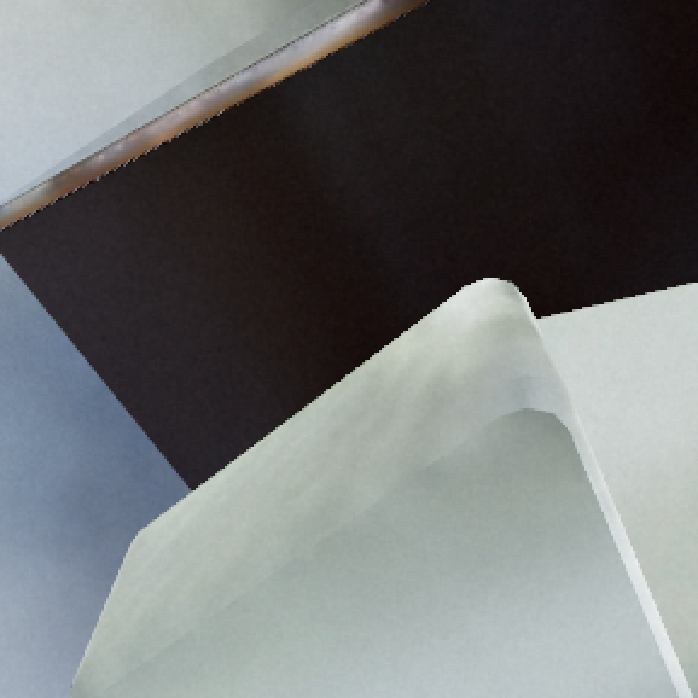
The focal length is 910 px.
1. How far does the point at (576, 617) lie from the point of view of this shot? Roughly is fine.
Depth: 10 cm.
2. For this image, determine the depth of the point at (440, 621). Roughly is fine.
It's about 10 cm away.
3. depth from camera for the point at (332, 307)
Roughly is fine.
87 cm or so.
